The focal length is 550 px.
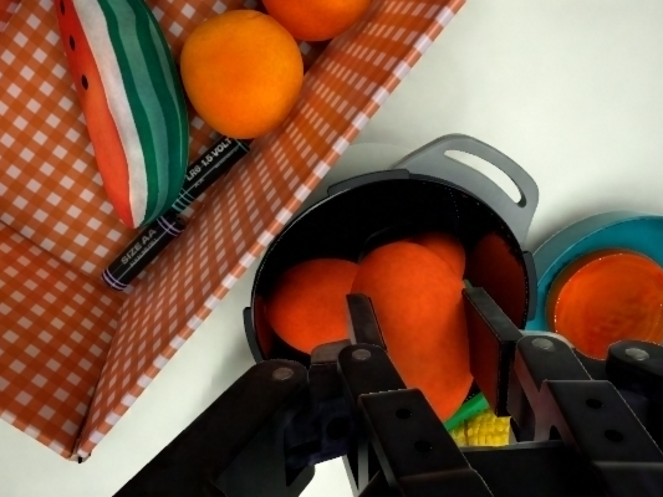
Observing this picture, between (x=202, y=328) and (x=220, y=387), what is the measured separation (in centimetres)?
3.8

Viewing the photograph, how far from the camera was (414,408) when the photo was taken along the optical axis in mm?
95

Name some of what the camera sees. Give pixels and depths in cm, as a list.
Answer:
- battery (193,180): 26.4 cm
- watermelon slice plush (147,100): 23.2 cm

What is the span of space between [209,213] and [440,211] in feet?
0.391

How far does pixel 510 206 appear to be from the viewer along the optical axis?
0.691 feet

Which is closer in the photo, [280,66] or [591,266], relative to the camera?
[280,66]

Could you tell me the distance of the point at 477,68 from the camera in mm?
279

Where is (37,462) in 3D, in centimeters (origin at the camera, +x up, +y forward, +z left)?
(-12.9, 32.5, 17.7)

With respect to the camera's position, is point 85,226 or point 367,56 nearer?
point 367,56

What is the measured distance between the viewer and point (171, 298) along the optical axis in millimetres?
231

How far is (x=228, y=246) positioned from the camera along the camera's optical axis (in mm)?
213

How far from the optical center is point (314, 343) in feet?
0.754

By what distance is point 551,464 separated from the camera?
9.0 cm

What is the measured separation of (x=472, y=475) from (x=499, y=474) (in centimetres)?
1.4

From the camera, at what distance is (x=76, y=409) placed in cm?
22.9

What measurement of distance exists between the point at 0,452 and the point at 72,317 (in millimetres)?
130

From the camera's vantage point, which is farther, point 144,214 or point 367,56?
point 144,214

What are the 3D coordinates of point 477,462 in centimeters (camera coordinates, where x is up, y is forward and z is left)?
(-3.6, 9.1, -2.4)
